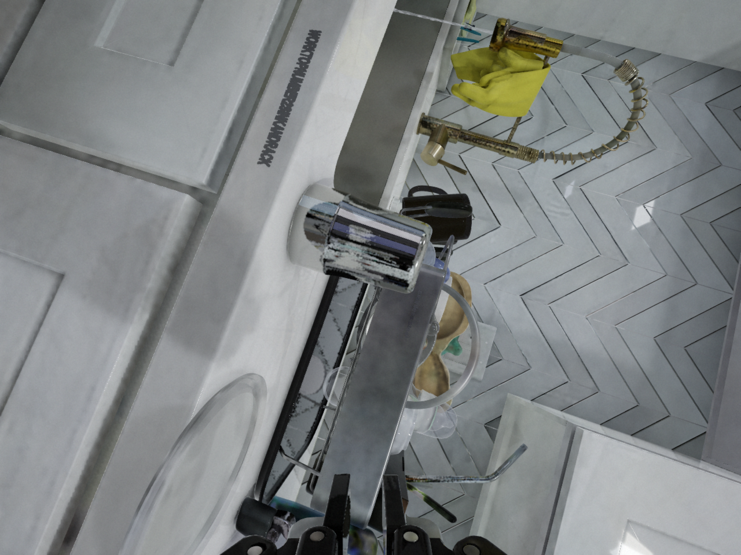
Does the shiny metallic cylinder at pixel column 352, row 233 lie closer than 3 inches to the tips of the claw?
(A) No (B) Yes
A
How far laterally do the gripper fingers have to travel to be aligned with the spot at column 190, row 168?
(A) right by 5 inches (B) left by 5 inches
B
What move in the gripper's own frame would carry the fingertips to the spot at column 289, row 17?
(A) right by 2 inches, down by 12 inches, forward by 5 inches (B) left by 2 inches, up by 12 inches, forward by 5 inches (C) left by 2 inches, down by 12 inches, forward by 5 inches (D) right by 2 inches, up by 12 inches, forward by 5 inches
B
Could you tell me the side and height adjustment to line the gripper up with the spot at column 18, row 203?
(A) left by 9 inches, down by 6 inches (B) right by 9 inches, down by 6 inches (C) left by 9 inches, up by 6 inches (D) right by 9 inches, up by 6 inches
C
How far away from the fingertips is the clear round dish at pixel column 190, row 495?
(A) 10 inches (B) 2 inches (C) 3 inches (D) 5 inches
D
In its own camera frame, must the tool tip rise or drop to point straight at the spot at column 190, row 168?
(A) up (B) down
A
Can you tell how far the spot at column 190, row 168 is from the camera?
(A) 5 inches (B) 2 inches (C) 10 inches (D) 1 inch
C
